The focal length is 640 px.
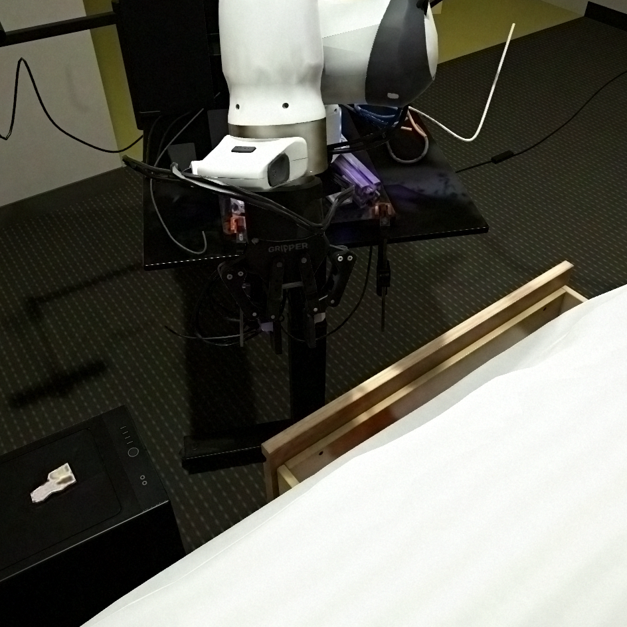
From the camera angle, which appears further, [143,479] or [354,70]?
[143,479]

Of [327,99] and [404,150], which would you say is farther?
[404,150]

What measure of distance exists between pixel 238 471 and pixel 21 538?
2.226ft

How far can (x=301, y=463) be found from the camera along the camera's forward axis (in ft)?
2.77

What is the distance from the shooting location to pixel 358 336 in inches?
77.73

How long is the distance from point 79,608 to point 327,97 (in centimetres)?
97.4

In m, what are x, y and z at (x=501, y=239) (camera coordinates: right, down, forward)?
(0.680, -0.269, 2.324)

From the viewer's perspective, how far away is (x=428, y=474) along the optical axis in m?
0.31

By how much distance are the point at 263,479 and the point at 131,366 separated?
1.832 ft

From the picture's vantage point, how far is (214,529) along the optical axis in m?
1.52

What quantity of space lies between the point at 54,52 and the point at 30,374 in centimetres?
107.7

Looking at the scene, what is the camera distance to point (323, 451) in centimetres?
86.2

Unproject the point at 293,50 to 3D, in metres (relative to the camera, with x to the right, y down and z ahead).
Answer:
(-0.016, -0.211, 0.516)

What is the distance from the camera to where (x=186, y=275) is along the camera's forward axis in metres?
2.18

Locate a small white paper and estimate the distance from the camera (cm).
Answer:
(62,473), 108.9 cm

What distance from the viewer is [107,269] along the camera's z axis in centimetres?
220.5

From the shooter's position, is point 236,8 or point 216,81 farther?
point 216,81

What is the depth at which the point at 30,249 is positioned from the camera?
2283mm
